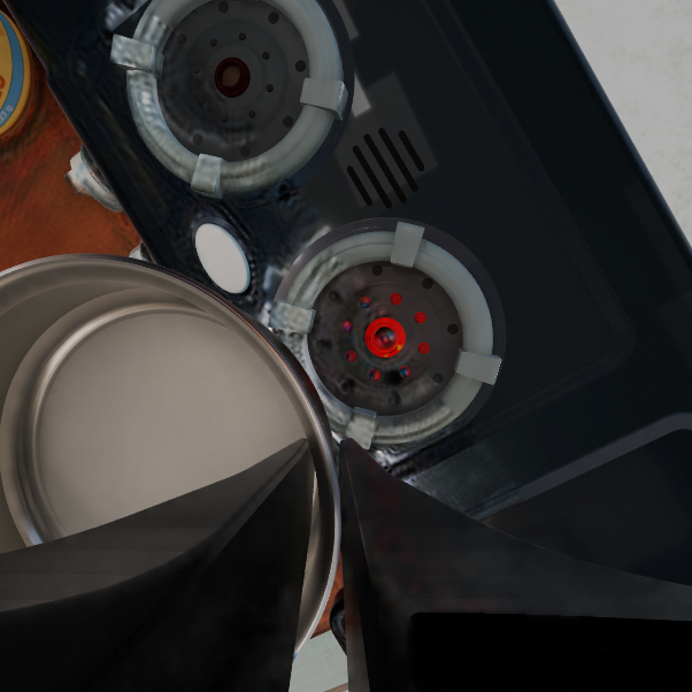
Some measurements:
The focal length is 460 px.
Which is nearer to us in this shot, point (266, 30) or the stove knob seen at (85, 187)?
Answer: Point (266, 30).
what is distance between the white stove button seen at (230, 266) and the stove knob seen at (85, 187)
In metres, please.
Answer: 0.079 m.
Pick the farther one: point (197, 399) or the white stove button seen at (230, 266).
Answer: The white stove button seen at (230, 266).
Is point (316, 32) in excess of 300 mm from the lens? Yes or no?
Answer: No.
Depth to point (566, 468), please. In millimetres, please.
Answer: 173 mm.
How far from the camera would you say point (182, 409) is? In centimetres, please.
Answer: 11.7 cm.
